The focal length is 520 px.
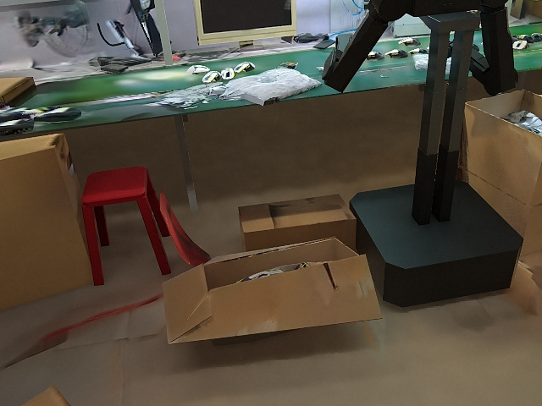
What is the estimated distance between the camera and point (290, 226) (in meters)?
2.358

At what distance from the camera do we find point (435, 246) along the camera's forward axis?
2167 mm

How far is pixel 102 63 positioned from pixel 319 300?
1889 mm

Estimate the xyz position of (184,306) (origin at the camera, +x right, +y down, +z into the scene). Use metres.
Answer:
(-0.338, 0.404, 2.022)

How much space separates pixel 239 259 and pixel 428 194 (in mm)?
857

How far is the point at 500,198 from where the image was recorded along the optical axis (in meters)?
2.436

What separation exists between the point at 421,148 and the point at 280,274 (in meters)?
0.781

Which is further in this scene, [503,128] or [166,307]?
[503,128]

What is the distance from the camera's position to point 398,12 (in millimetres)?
1902

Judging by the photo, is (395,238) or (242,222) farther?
(242,222)

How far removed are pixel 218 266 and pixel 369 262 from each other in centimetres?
67.6

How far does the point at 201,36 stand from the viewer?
9.576 ft

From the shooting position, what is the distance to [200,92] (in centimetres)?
248.3

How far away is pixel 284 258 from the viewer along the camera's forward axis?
2.291 metres

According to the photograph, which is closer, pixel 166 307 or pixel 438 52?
pixel 438 52

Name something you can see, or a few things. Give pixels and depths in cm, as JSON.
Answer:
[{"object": "cardboard box", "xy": [343, 280], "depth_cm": 207.1}]

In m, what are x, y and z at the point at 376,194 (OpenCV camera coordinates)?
(0.516, -0.044, 2.541)

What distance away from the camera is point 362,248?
2.413 m
